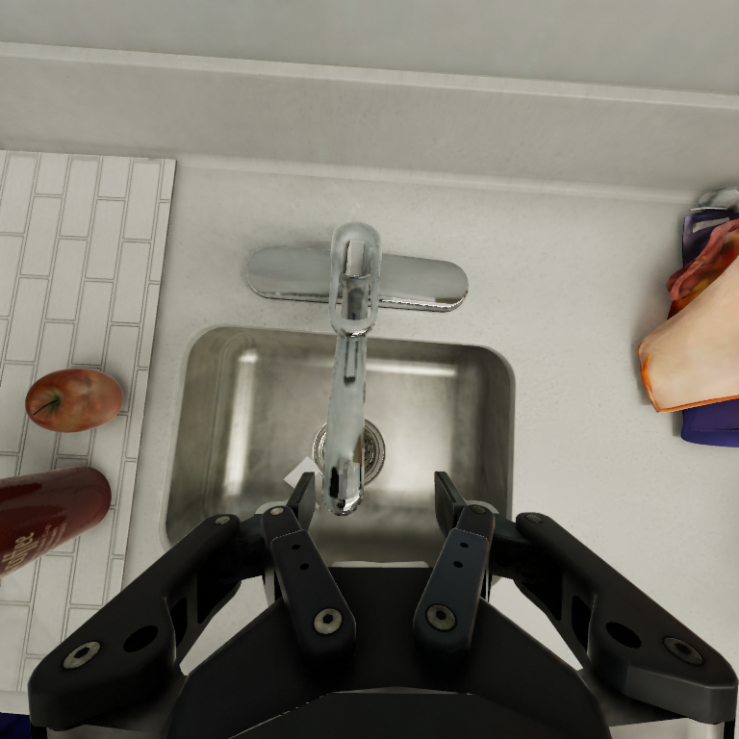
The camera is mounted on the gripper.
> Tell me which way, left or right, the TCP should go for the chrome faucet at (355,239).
left
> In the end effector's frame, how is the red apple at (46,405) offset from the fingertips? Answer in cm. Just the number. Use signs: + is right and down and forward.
[-30, -3, 10]
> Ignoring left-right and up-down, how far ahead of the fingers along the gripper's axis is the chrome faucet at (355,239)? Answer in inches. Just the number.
3
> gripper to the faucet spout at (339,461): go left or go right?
left
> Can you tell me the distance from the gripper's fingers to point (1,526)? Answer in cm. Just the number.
28
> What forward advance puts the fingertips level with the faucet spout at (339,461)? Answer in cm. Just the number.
1
